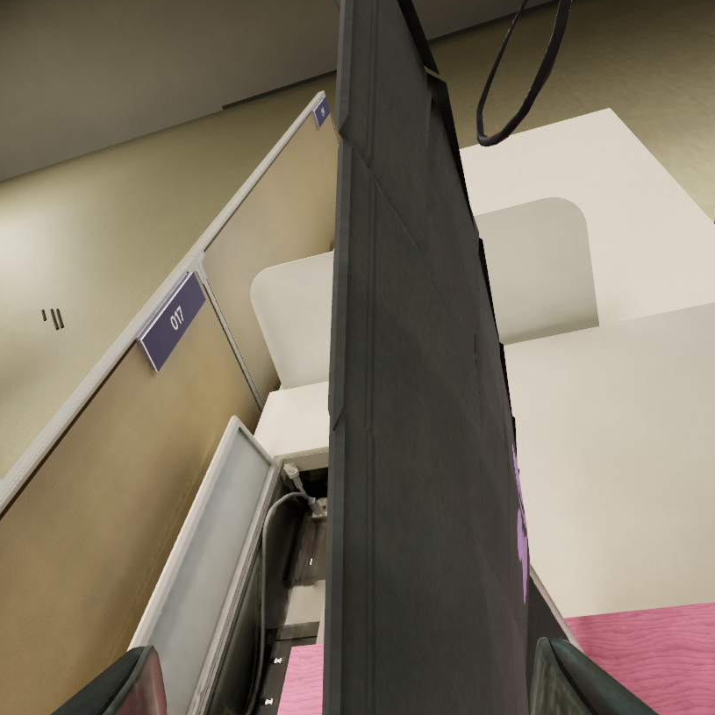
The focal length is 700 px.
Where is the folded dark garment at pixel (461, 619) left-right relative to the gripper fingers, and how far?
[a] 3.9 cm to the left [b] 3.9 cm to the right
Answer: b
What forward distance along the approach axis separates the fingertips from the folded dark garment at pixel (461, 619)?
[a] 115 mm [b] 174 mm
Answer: a
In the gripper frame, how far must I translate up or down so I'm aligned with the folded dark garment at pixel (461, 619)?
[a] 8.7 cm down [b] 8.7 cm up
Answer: a
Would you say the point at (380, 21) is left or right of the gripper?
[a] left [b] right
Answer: b
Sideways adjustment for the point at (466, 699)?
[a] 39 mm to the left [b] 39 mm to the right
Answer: b
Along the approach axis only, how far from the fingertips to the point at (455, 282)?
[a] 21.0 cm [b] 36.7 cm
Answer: a
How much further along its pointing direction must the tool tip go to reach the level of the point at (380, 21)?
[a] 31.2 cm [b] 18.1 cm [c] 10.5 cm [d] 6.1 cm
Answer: b
